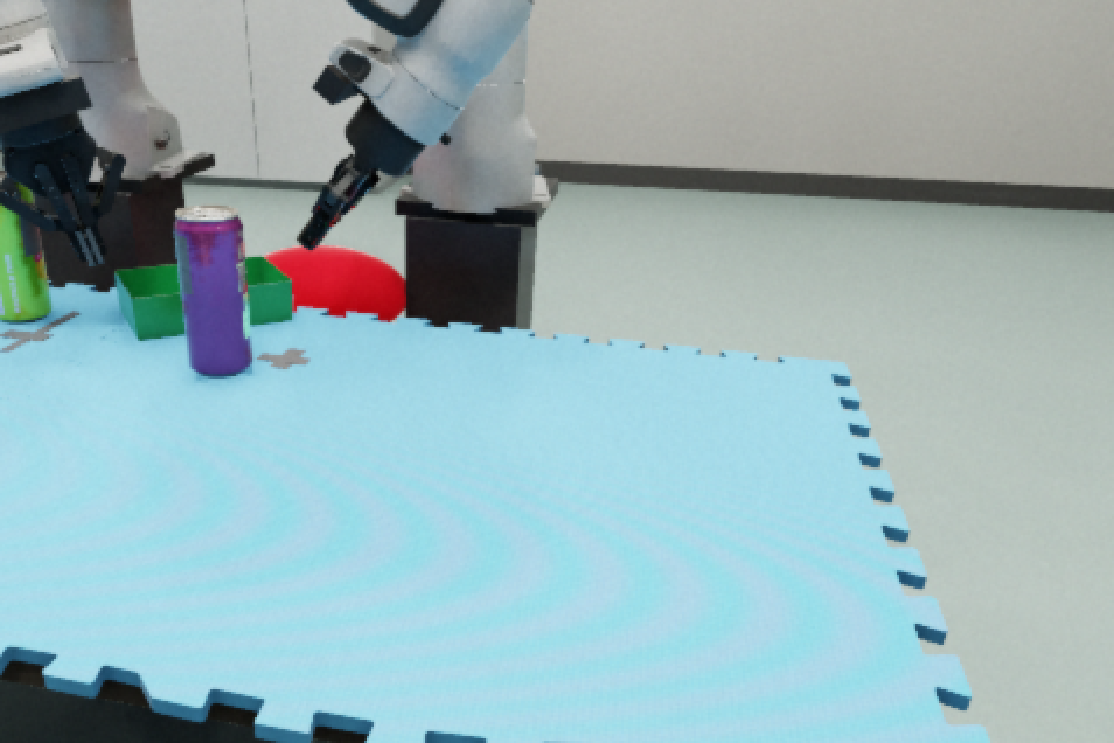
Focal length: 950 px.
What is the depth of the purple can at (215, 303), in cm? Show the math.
Real span ≈ 15.3 cm
Edges: (206, 205), (223, 378)
Span in pixels = √((223 - 206)² + (378 - 205)²) = 174 px
Distance = focal length × real span / span in pixels = 950 × 15.3 / 174 = 83.5 cm
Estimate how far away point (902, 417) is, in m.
1.77
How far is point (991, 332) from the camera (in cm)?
219.3
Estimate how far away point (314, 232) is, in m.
1.01
